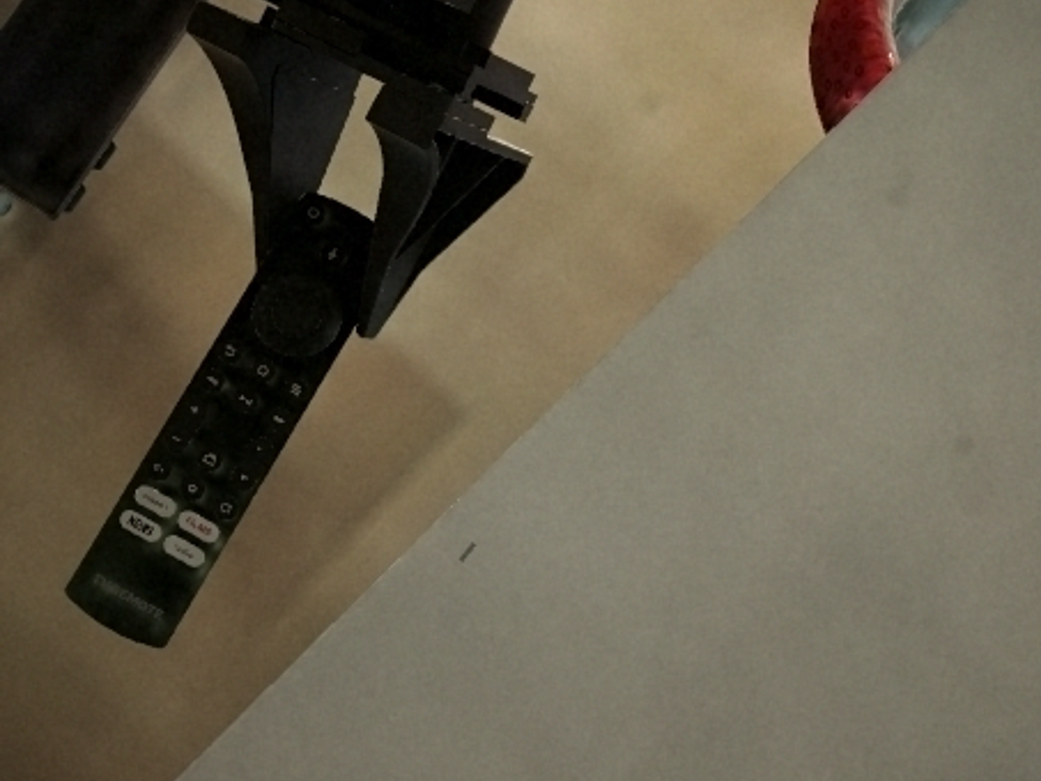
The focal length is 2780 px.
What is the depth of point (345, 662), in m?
0.800
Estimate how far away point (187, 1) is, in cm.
137.2
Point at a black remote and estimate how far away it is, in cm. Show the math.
Pixel: (272, 325)
Edges: (108, 629), (358, 211)
Span in the image = √((358 - 108)² + (629 - 211)²) = 487 px
Real span ≈ 15.8 cm
Depth = focal length × real span / span in the image = 2780 × 15.8 / 487 = 90.2 cm
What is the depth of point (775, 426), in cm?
82.2
